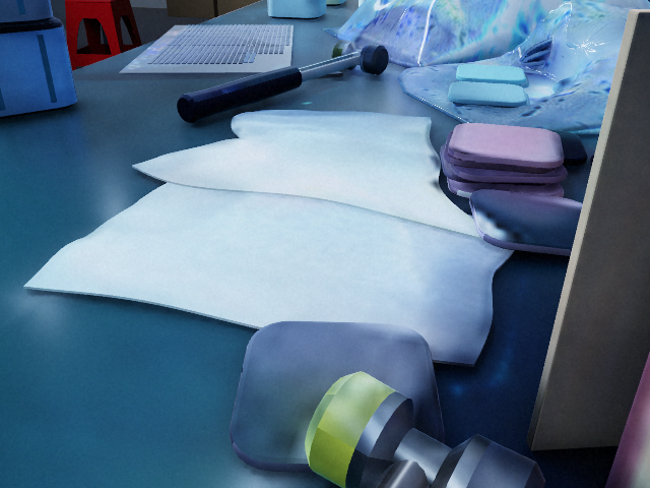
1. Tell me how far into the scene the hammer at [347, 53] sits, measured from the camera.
62.5 cm.
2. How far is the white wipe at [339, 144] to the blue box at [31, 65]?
25.9 cm.
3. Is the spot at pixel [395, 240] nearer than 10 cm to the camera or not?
No.
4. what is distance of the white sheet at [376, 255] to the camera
28.5 cm.
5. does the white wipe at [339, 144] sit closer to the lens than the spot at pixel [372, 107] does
Yes.
